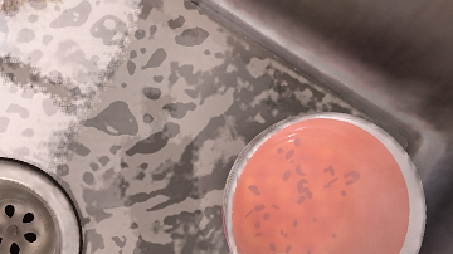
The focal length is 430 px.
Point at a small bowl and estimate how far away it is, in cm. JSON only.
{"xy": [350, 190], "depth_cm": 28.9}
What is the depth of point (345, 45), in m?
0.253
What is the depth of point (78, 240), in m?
0.290
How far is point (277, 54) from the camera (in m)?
0.296
